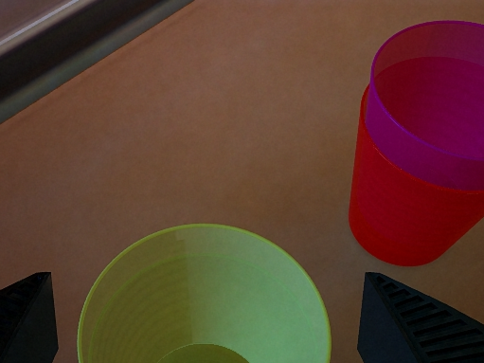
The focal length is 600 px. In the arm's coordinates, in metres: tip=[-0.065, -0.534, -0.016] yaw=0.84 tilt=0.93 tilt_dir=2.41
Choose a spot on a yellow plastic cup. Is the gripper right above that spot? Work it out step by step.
Yellow plastic cup: at (155, 347)
Spot straight below the gripper: (206, 353)
Error right in the picture ≈ -0.021 m
Error up in the picture ≈ -0.001 m
Picture right, in the arm's axes = (cos(yaw), sin(yaw)) = (cos(0.84), sin(0.84)) = (0.667, 0.745)
Picture up, in the arm's axes = (-sin(yaw), cos(yaw)) = (-0.745, 0.667)
Move = error right * picture right + error up * picture up = -0.021 * (0.667, 0.745) + (-0.001) * (-0.745, 0.667) = (-0.013, -0.016) m
New position = tip + move = (-0.065, -0.534) + (-0.013, -0.016) = (-0.078, -0.550) m
Distance to move = sqrt((-0.013)^2 + (-0.016)^2) = 0.021 m
Lined up (within 0.02 m)? 0.021 >= 0.02, so no
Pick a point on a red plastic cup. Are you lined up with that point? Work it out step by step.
Red plastic cup: at (402, 211)
Spot straight below the gripper: (206, 353)
Error right in the picture ≈ 0.086 m
Error up in the picture ≈ 0.053 m
Picture right, in the arm's axes = (cos(yaw), sin(yaw)) = (cos(0.84), sin(0.84)) = (0.667, 0.745)
Picture up, in the arm's axes = (-sin(yaw), cos(yaw)) = (-0.745, 0.667)
Move = error right * picture right + error up * picture up = 0.086 * (0.667, 0.745) + 0.053 * (-0.745, 0.667) = (0.018, 0.099) m
New position = tip + move = (-0.065, -0.534) + (0.018, 0.099) = (-0.047, -0.435) m
Distance to move = sqrt(0.018^2 + 0.099^2) = 0.101 m
Lined up (within 0.02 m)? 0.101 >= 0.02, so no
